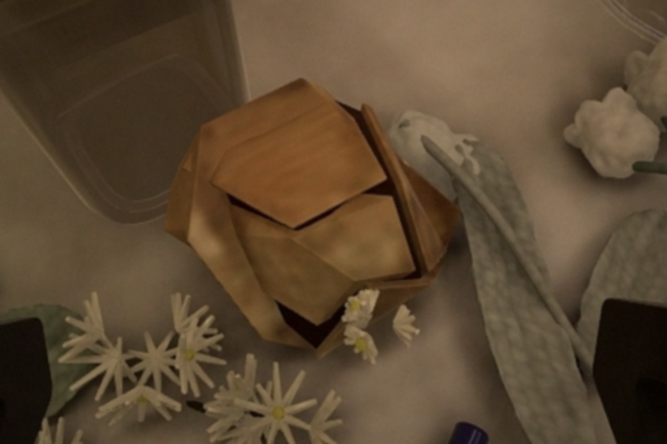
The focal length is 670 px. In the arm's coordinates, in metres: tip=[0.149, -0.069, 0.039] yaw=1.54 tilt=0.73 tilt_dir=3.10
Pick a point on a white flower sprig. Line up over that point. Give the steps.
White flower sprig: at (95, 324)
Spot straight below the gripper: (321, 406)
Offset right in the picture: about -0.056 m
Offset up in the picture: about 0.017 m
Picture right, in the arm's axes = (cos(yaw), sin(yaw)) = (cos(1.54), sin(1.54)) = (0.031, 1.000)
Picture up, in the arm's axes = (-sin(yaw), cos(yaw)) = (-1.000, 0.031)
Move = offset right * picture right + offset up * picture up = -0.056 * (0.031, 1.000) + 0.017 * (-1.000, 0.031) = (-0.019, -0.055) m
Goal = tip + move = (0.149, -0.069) + (-0.019, -0.055) = (0.130, -0.124) m
Distance to move = sqrt((-0.019)^2 + (-0.055)^2) = 0.058 m
Lined up before the move (within 0.02 m)? 0.058 >= 0.02, so no
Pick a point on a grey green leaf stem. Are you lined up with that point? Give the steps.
Grey green leaf stem: at (512, 314)
Spot straight below the gripper: (321, 406)
Offset right in the picture: about 0.048 m
Offset up in the picture: about 0.022 m
Picture right, in the arm's axes = (cos(yaw), sin(yaw)) = (cos(1.54), sin(1.54)) = (0.031, 1.000)
Picture up, in the arm's axes = (-sin(yaw), cos(yaw)) = (-1.000, 0.031)
Move = offset right * picture right + offset up * picture up = 0.048 * (0.031, 1.000) + 0.022 * (-1.000, 0.031) = (-0.021, 0.049) m
Goal = tip + move = (0.149, -0.069) + (-0.021, 0.049) = (0.128, -0.020) m
Distance to move = sqrt((-0.021)^2 + 0.049^2) = 0.053 m
Lined up (within 0.02 m)? 0.053 >= 0.02, so no
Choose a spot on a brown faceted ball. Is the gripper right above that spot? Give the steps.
Brown faceted ball: at (284, 238)
Spot straight below the gripper: (321, 406)
Offset right in the picture: about -0.009 m
Offset up in the picture: about 0.030 m
Picture right, in the arm's axes = (cos(yaw), sin(yaw)) = (cos(1.54), sin(1.54)) = (0.031, 1.000)
Picture up, in the arm's axes = (-sin(yaw), cos(yaw)) = (-1.000, 0.031)
Move = offset right * picture right + offset up * picture up = -0.009 * (0.031, 1.000) + 0.030 * (-1.000, 0.031) = (-0.030, -0.008) m
Goal = tip + move = (0.149, -0.069) + (-0.030, -0.008) = (0.119, -0.077) m
Distance to move = sqrt((-0.030)^2 + (-0.008)^2) = 0.031 m
Lined up (within 0.02 m)? 0.031 >= 0.02, so no
